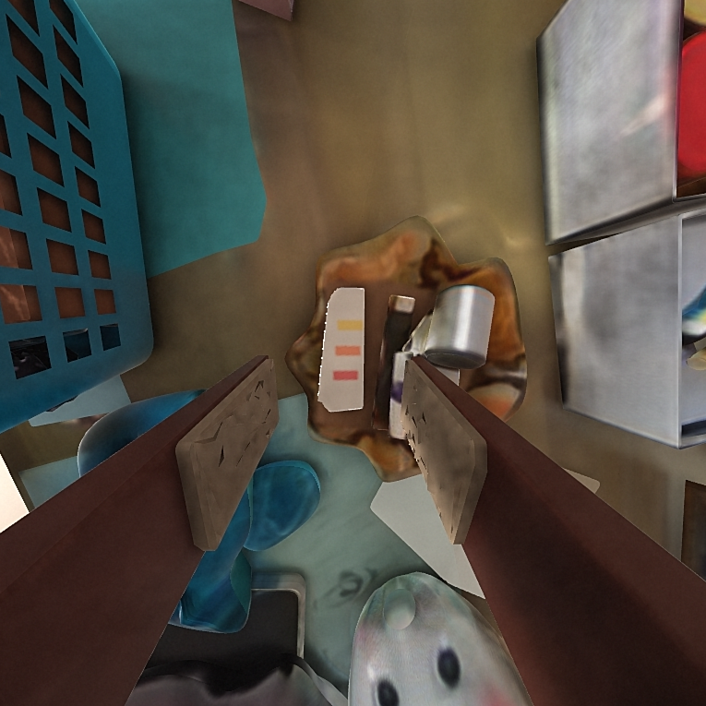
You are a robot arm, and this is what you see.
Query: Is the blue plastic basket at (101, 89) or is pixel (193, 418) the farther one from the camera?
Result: I think the blue plastic basket at (101, 89).
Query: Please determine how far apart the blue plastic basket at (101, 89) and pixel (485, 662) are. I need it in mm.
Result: Around 376 mm, point to point.
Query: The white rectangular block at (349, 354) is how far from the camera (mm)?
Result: Somewhere near 135 mm.
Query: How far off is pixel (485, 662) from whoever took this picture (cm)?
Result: The depth is 13.2 cm.
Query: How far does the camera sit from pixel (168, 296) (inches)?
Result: 5.5 in from the camera.
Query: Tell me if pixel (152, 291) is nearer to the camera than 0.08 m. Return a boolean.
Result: false
